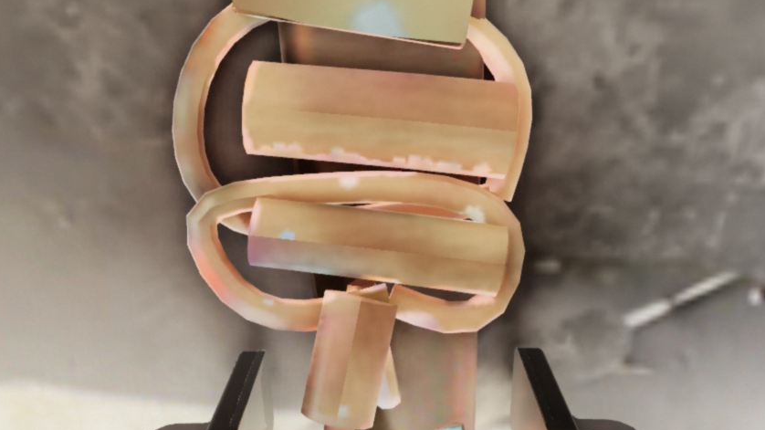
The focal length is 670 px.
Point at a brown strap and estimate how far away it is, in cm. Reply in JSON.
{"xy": [417, 195], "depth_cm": 13.0}
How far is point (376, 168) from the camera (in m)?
0.145
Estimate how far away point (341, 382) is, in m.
0.129
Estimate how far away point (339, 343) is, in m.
0.129
